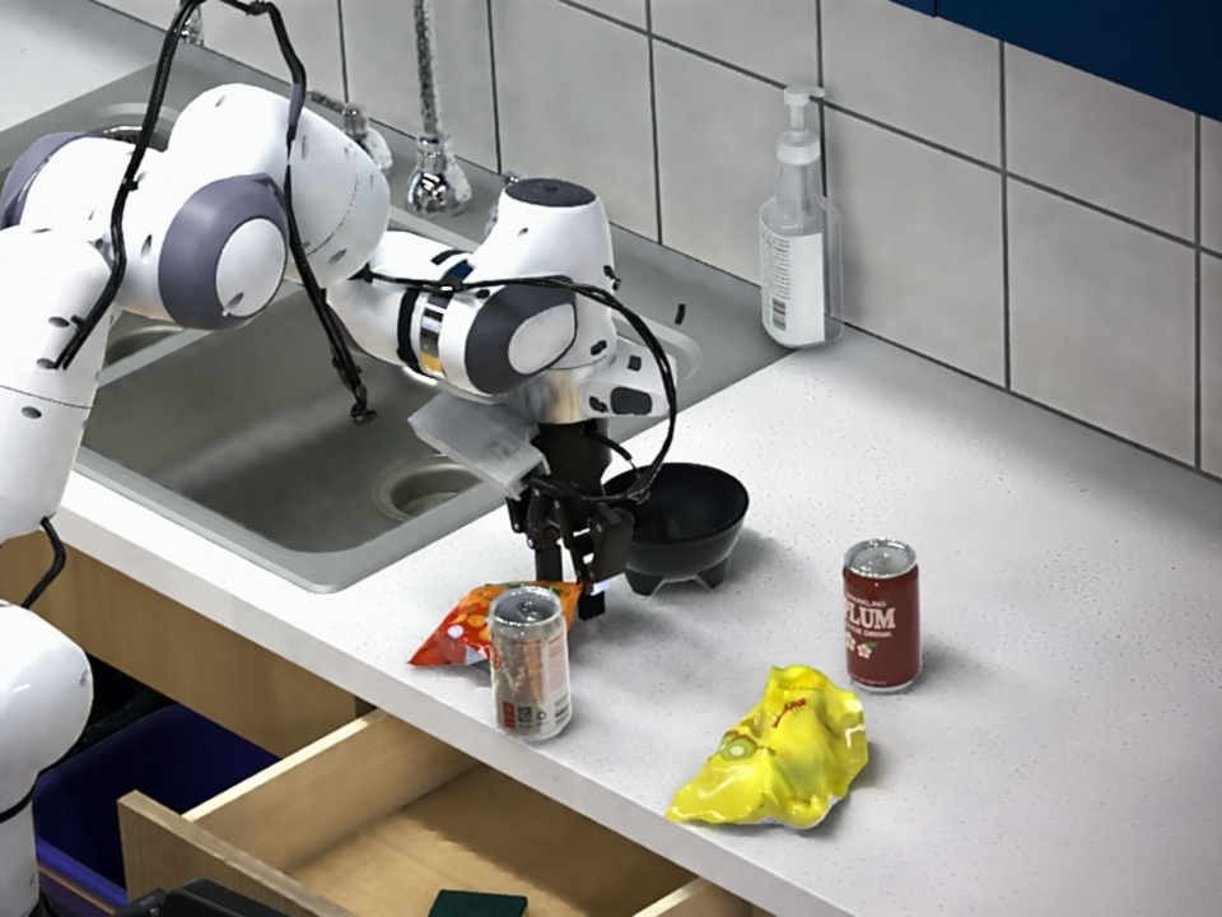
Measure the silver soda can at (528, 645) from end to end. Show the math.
Actual size ≈ 11.4 cm
Edges: (524, 587), (535, 739)
Size in the image = sqrt((535 - 524)^2 + (739 - 587)^2) = 152 px
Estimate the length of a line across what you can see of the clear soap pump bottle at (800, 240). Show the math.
Actual size ≈ 22.8 cm
Edges: (795, 85), (804, 347)
Size in the image = sqrt((804 - 795)^2 + (347 - 85)^2) = 262 px
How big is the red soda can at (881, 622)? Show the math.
Actual size ≈ 11.5 cm
Edges: (879, 538), (884, 691)
Size in the image = sqrt((884 - 879)^2 + (691 - 538)^2) = 153 px
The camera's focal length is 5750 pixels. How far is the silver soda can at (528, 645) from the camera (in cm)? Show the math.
Distance from the camera = focal length * actual size / size in the image = 5750 * 11.4 / 152 = 431.2 cm
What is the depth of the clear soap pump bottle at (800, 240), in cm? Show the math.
Distance from the camera = focal length * actual size / size in the image = 5750 * 22.8 / 262 = 500.4 cm
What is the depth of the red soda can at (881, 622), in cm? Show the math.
Distance from the camera = focal length * actual size / size in the image = 5750 * 11.5 / 153 = 432.2 cm
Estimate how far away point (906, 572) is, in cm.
428.1
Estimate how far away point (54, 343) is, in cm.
382.1
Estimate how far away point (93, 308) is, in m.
3.809
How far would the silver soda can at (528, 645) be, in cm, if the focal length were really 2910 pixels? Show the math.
Distance from the camera = focal length * actual size / size in the image = 2910 * 11.4 / 152 = 218.2 cm
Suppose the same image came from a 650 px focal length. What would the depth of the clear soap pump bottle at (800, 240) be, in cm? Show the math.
Distance from the camera = focal length * actual size / size in the image = 650 * 22.8 / 262 = 56.6 cm
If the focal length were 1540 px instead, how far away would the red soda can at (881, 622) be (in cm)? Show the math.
Distance from the camera = focal length * actual size / size in the image = 1540 * 11.5 / 153 = 115.8 cm
